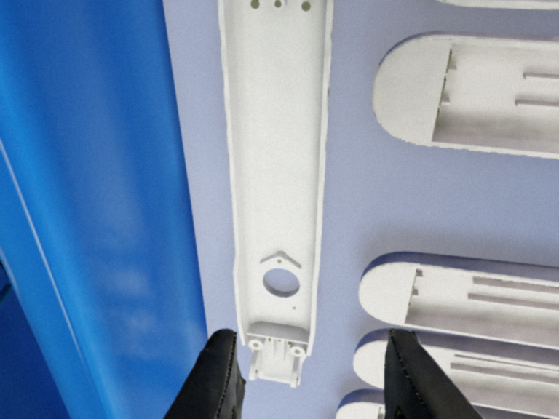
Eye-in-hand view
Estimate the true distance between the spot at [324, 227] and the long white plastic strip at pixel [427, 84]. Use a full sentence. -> The real-world distance between the spot at [324, 227] and the long white plastic strip at pixel [427, 84] is approximately 6.2 centimeters.
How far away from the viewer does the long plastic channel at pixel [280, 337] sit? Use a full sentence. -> The long plastic channel at pixel [280, 337] has a depth from the camera of 18.6 centimeters.
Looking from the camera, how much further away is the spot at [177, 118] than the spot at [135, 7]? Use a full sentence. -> The front-to-back separation from the spot at [135, 7] back to the spot at [177, 118] is 3.2 centimeters.
